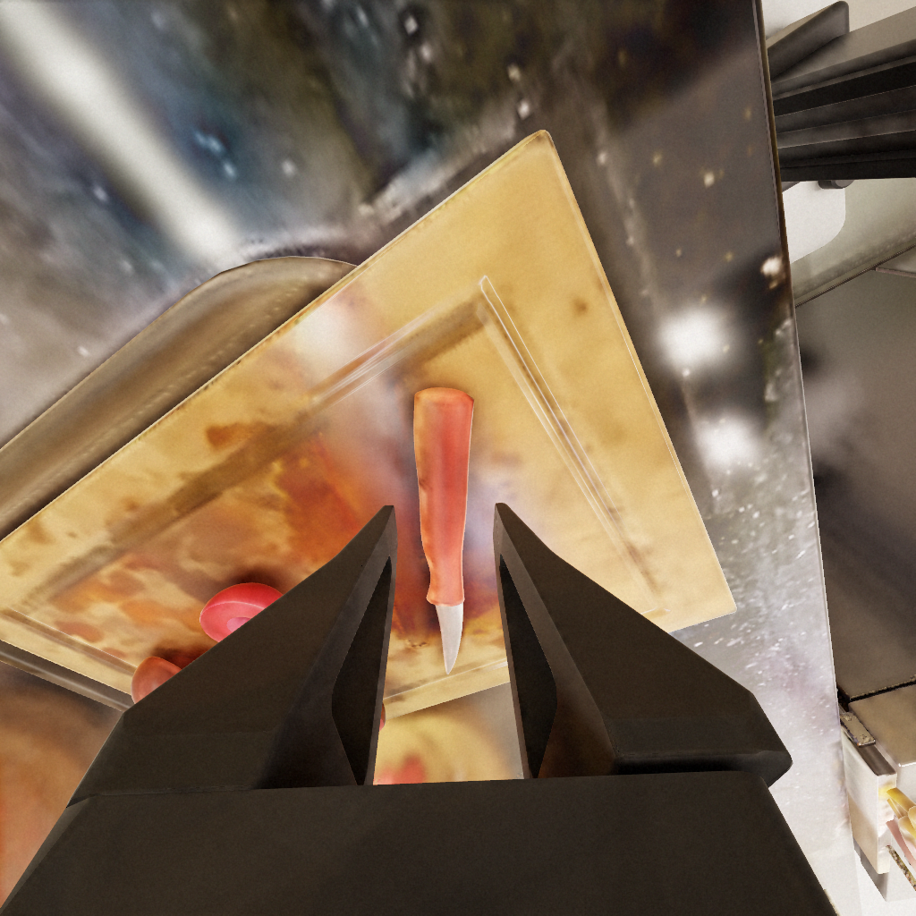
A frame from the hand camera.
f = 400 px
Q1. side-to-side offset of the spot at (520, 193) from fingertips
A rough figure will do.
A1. right by 2 centimetres

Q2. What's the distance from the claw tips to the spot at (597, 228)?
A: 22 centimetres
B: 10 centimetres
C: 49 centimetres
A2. B

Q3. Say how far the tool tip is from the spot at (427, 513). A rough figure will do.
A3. 1 centimetre

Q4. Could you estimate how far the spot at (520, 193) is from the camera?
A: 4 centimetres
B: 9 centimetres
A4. B

